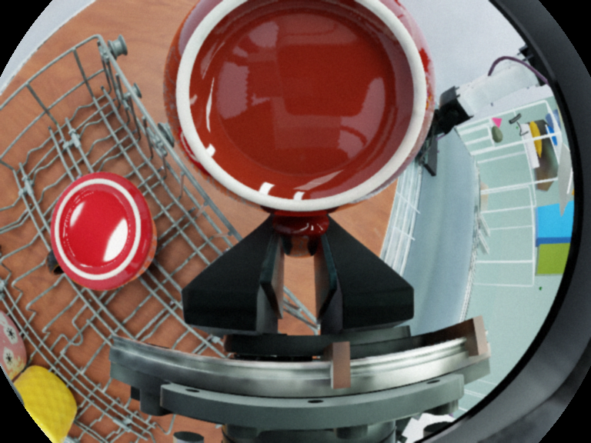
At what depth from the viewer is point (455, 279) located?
56.4 centimetres

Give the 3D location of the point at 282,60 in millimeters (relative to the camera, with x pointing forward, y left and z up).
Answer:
(39, 3, 34)

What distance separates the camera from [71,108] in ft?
0.519

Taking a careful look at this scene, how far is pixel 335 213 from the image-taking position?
33.4cm

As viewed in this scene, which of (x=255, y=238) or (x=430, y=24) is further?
(x=430, y=24)

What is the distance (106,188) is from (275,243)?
0.137m

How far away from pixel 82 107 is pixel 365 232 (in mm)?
449

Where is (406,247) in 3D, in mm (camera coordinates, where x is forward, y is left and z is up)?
(432, -232, -54)

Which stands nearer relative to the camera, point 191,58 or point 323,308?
point 191,58

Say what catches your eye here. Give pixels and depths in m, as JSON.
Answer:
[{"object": "grey wire dish rack", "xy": [162, 132], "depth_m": 0.146}, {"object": "red cup", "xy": [110, 226], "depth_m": 0.120}]

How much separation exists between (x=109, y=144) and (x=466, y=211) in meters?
0.941

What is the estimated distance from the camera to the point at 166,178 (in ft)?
0.738

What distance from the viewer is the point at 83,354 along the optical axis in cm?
14.9

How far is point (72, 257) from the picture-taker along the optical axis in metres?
0.099

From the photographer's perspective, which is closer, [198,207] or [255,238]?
[255,238]

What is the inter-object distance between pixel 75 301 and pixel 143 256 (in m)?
0.152

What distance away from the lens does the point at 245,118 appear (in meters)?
0.047

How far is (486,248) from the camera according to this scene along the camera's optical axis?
2.621ft
